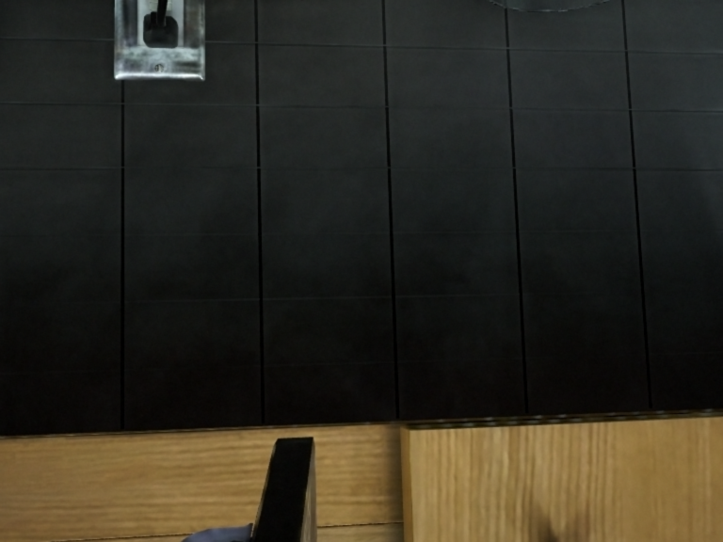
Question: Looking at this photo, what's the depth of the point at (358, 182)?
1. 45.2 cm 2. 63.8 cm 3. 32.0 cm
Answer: 2

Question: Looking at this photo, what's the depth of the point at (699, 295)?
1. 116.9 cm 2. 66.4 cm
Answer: 2

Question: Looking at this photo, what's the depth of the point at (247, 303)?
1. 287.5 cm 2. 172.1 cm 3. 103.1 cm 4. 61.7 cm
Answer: 4

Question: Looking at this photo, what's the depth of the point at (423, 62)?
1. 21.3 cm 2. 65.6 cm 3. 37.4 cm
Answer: 2

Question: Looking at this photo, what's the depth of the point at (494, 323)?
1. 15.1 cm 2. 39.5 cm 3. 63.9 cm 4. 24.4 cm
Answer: 3

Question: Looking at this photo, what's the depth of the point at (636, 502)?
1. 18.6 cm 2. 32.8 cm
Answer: 2

